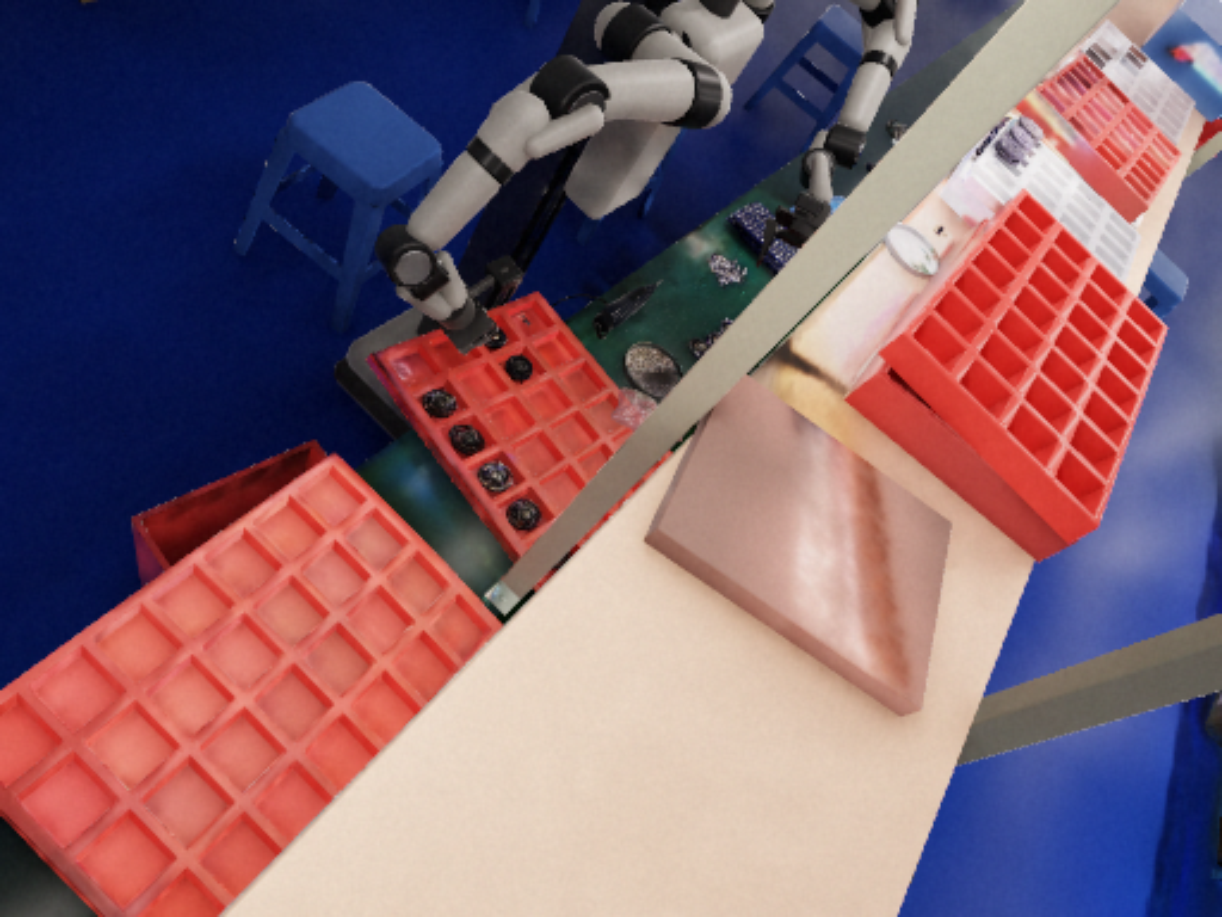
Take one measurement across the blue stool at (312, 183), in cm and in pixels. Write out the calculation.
True size ≈ 29.1 cm
Edges: (270, 157), (379, 224)
Size in pixels = √((379 - 270)² + (224 - 157)²) = 128 px
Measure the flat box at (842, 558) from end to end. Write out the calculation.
True size ≈ 30.3 cm
Edges: (685, 451), (935, 622)
Size in pixels = √((935 - 685)² + (622 - 451)²) = 303 px
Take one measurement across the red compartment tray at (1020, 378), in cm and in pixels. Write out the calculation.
True size ≈ 30.7 cm
Edges: (950, 267), (1126, 444)
Size in pixels = √((1126 - 950)² + (444 - 267)²) = 250 px
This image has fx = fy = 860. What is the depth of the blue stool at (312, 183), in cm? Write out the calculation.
Depth = focal length × true size / size in pixels = 860 × 29.1 / 128 = 195.5 cm
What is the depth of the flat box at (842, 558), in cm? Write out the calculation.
Depth = focal length × true size / size in pixels = 860 × 30.3 / 303 = 86.0 cm
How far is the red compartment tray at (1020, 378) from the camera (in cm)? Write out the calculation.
Depth = focal length × true size / size in pixels = 860 × 30.7 / 250 = 105.6 cm
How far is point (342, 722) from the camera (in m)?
1.03
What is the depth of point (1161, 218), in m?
1.79
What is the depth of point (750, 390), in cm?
89.6
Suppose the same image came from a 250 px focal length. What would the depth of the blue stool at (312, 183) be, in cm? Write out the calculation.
Depth = focal length × true size / size in pixels = 250 × 29.1 / 128 = 56.8 cm
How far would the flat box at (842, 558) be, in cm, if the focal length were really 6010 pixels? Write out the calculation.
Depth = focal length × true size / size in pixels = 6010 × 30.3 / 303 = 601.0 cm
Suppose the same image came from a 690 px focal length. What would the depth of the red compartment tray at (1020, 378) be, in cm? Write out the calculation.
Depth = focal length × true size / size in pixels = 690 × 30.7 / 250 = 84.7 cm
